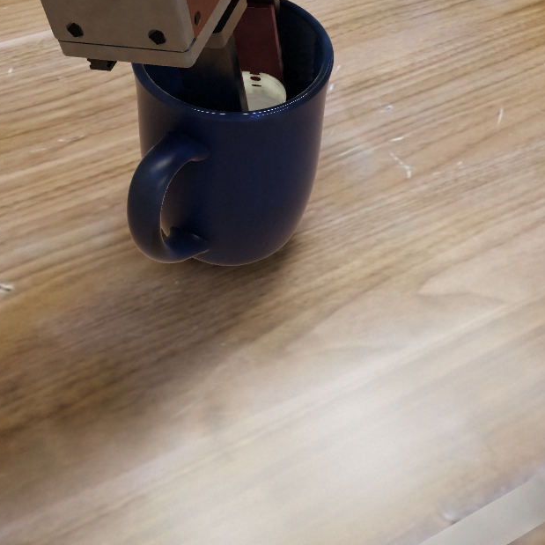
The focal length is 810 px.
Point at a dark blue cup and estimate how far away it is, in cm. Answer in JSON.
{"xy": [253, 167], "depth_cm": 31.8}
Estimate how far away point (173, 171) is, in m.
0.295
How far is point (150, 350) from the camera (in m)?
0.354
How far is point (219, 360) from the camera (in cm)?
35.3
